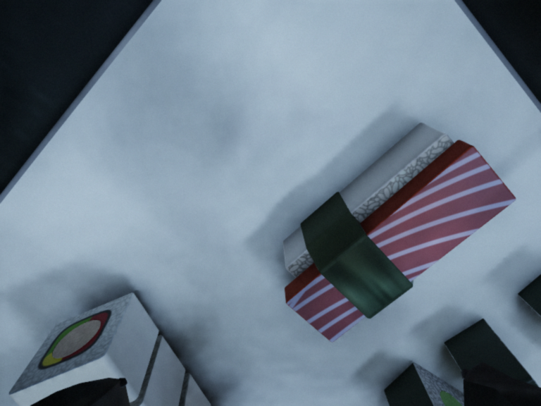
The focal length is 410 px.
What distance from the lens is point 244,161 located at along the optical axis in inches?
6.02

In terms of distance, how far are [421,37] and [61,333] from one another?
171mm

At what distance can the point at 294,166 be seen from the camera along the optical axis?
15.4 cm

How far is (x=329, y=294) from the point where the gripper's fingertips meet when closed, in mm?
64

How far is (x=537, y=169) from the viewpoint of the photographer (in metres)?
0.157

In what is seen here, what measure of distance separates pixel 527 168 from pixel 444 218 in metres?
0.056

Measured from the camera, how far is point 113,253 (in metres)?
0.166

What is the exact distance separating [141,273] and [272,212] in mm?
61

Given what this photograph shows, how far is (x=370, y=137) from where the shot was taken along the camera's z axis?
15.1cm

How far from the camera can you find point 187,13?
13.4 cm

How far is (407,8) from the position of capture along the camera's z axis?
5.33 inches

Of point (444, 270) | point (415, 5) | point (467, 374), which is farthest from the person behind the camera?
point (444, 270)

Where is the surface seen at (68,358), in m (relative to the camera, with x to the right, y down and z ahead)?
(-0.068, 0.052, 0.137)

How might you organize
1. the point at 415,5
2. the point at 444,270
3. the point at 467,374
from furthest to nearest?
the point at 444,270, the point at 415,5, the point at 467,374

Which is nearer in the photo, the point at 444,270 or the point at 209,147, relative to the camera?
the point at 209,147

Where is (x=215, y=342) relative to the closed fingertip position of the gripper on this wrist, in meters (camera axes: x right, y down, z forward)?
(-0.027, 0.028, 0.107)

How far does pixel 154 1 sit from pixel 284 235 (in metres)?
0.096

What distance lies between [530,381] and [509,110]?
99 millimetres

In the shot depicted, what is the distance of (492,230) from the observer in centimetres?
16.6

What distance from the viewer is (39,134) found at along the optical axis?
0.156 m

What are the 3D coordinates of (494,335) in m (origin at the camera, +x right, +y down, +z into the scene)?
(0.094, 0.055, 0.170)

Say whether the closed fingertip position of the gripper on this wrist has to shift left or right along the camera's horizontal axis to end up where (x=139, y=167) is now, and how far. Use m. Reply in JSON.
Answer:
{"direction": "left", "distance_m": 0.052}

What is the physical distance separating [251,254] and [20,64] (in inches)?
4.36

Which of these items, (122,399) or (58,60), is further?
(58,60)

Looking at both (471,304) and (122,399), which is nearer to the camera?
(122,399)

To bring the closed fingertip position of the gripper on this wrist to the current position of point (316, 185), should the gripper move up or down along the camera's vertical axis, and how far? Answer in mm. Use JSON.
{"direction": "up", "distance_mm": 41}

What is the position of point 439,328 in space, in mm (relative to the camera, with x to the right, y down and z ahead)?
(77, 57, 183)
